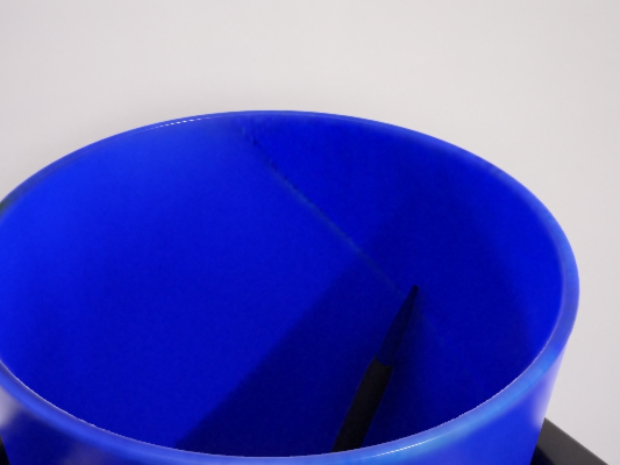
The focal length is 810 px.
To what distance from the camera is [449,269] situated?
113mm

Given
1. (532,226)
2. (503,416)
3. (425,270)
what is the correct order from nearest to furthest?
(503,416) < (532,226) < (425,270)

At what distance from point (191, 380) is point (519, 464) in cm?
6.9

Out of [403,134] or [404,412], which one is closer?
[403,134]

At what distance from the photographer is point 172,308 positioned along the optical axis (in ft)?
0.412

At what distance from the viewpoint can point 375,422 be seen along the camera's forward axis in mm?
138

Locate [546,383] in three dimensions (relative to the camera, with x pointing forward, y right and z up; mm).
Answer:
(74, 21, -14)

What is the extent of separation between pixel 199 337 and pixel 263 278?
0.014 m

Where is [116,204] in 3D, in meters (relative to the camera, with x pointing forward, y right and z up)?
(0.111, -0.026, 0.004)

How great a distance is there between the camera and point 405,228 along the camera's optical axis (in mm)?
117

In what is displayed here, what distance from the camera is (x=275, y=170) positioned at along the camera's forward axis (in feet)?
0.389

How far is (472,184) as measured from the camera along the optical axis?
0.344 ft

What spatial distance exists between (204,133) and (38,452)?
0.055m

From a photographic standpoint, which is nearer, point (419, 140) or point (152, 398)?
point (419, 140)

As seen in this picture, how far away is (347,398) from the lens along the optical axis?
139 millimetres

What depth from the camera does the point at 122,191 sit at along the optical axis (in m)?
0.111

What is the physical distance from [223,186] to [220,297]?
0.020m

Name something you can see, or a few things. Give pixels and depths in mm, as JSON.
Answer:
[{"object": "screwdriver", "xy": [394, 336], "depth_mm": 122}]
